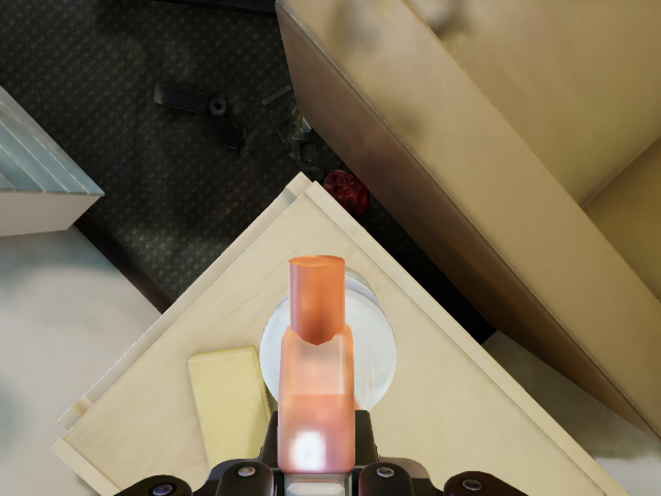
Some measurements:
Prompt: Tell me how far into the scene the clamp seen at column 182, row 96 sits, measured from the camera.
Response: Estimated at 113.3 cm.

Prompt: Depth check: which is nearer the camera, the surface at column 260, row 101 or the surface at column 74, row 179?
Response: The surface at column 74, row 179 is in front.

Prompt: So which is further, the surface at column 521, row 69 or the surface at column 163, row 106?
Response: The more distant is the surface at column 163, row 106.

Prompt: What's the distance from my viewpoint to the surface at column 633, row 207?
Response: 65.8 cm from the camera.

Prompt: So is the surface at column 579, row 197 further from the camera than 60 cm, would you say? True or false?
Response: True.

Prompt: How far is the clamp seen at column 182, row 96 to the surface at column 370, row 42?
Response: Somewhere around 79.4 cm.

